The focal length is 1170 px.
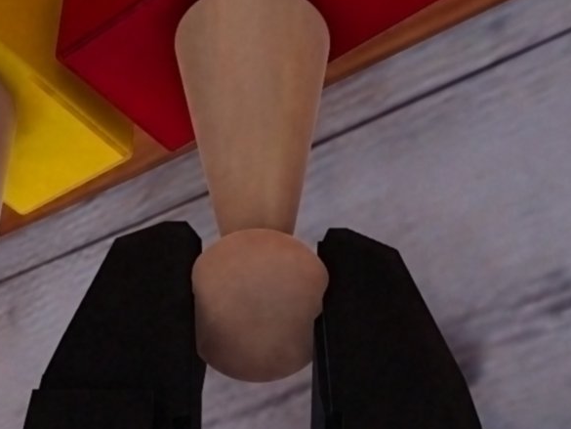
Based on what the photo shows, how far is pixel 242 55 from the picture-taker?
0.17m

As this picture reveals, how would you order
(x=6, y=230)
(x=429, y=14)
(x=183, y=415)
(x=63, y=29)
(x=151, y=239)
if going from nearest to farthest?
(x=183, y=415) → (x=151, y=239) → (x=63, y=29) → (x=429, y=14) → (x=6, y=230)

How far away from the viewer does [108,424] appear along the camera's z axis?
0.12 meters

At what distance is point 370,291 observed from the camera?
5.77 inches

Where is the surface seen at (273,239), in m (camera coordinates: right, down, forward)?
(-0.001, 0.003, 0.147)

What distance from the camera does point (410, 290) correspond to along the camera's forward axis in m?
0.15

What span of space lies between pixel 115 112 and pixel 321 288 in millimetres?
81

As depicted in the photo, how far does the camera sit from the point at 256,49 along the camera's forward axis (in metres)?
0.17

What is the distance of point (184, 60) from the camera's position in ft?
0.58

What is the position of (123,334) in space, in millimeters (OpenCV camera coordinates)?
(-19, 14, 137)

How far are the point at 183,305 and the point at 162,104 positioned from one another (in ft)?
0.22

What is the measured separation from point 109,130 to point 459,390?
10.0cm

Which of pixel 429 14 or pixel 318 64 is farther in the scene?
pixel 429 14

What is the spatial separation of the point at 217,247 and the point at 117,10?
0.06 metres

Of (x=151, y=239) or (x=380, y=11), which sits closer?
(x=151, y=239)

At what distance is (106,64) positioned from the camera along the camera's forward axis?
19.4cm

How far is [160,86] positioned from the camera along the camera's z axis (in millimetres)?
198

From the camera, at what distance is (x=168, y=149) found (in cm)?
21.0

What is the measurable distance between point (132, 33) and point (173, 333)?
6.9 centimetres

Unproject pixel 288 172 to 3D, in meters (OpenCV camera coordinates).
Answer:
(0.000, -0.006, 0.160)

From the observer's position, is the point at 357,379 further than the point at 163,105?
No

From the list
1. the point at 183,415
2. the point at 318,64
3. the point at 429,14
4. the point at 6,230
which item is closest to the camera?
the point at 183,415

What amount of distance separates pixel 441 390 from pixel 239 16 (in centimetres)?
6.8
